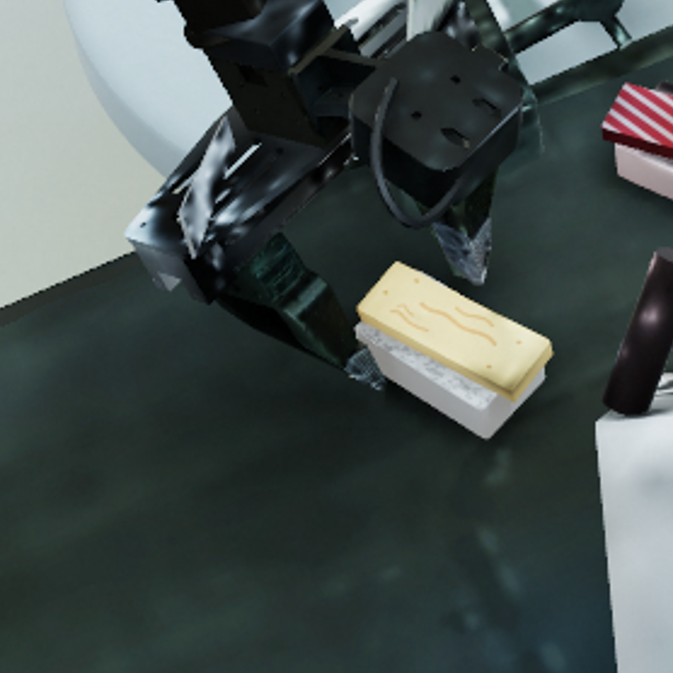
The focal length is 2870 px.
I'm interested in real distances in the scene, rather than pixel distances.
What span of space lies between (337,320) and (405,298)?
4.8 centimetres

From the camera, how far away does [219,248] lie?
3.308ft

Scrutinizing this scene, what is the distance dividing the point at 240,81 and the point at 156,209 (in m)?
0.06

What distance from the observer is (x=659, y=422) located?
91.6 cm

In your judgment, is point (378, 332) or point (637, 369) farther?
point (378, 332)

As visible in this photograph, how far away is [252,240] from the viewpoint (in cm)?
101.7

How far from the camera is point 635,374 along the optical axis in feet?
3.01

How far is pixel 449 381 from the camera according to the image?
1068 mm

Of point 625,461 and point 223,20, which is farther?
point 223,20

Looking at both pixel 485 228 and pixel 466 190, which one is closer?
pixel 466 190

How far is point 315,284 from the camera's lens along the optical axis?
40.40 inches

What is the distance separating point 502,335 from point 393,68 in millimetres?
143

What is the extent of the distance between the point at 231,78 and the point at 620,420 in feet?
0.66

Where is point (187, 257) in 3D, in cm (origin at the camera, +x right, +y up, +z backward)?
(-5.2, 2.7, -99.6)

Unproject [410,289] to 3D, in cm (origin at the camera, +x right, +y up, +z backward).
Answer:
(2.8, 1.8, -108.4)

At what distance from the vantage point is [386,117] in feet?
3.10

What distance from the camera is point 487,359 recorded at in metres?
1.06
